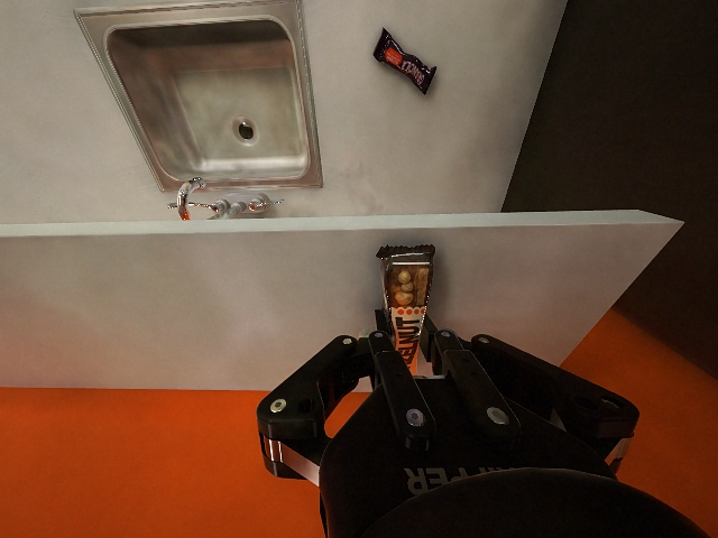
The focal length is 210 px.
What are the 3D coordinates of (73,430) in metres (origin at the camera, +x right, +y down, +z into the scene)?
(-0.298, 0.169, 0.223)

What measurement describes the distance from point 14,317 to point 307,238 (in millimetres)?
288

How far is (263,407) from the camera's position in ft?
0.25

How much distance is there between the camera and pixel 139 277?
16.0cm

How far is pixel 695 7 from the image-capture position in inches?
10.20

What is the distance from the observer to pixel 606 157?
0.36 m

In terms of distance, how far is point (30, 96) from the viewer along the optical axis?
0.52m

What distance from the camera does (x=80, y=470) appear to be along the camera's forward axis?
195mm

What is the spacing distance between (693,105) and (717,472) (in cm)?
39.5

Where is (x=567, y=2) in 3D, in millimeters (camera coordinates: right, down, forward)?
(410, -525, 420)

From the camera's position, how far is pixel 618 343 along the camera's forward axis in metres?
0.29

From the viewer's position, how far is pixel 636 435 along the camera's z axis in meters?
0.20

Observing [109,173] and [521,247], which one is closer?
[521,247]

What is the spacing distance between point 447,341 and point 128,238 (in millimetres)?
211

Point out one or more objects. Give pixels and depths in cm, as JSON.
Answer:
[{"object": "purple snack bar", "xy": [408, 63], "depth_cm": 45.3}, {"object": "faucet spout", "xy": [186, 187], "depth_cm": 40.8}]

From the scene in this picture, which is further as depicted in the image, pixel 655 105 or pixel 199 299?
pixel 655 105

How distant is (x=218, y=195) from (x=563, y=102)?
0.86 metres

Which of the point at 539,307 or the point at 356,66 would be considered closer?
the point at 539,307
